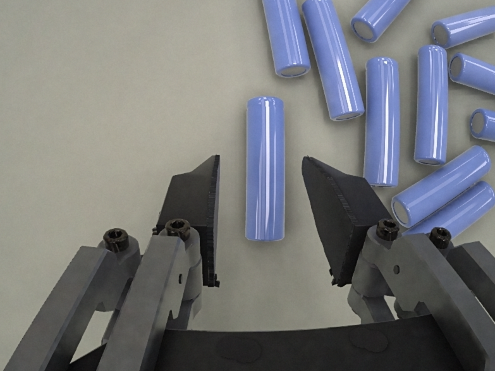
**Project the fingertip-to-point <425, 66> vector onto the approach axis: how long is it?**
4.0cm

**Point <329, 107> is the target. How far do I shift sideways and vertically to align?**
right 3.6cm / up 1.6cm

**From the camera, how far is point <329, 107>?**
15.4cm

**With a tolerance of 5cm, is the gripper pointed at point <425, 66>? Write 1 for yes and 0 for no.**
0

